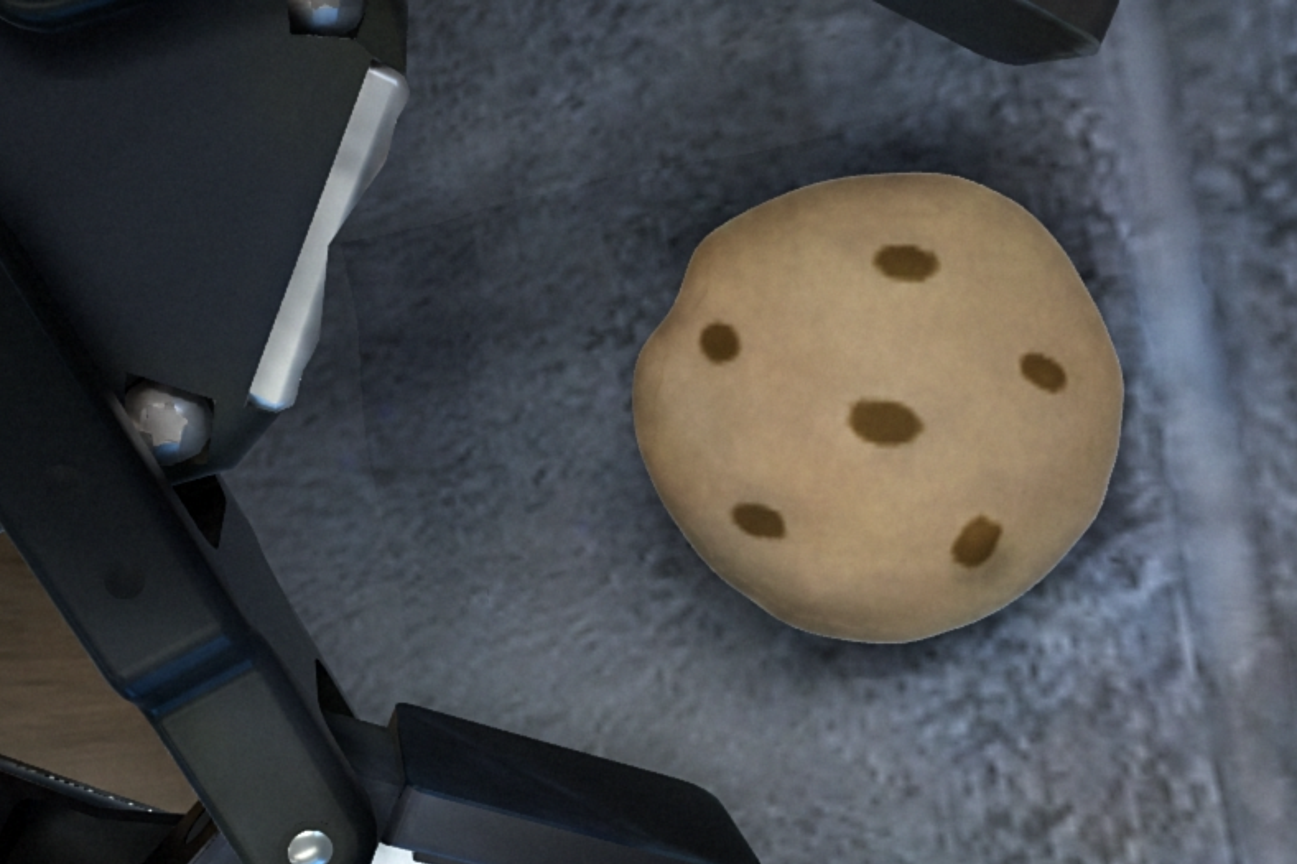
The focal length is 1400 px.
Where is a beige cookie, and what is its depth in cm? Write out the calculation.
Pixel: (914, 326)
Edges: (668, 512), (1092, 300)
Apparent size = sqrt((1092 - 668)^2 + (512 - 300)^2) = 474 px
Actual size ≈ 5.1 cm
Distance = focal length * actual size / apparent size = 1400 * 5.1 / 474 = 15.1 cm
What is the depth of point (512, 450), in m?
0.188
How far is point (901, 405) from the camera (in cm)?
14.2
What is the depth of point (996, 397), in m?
0.143
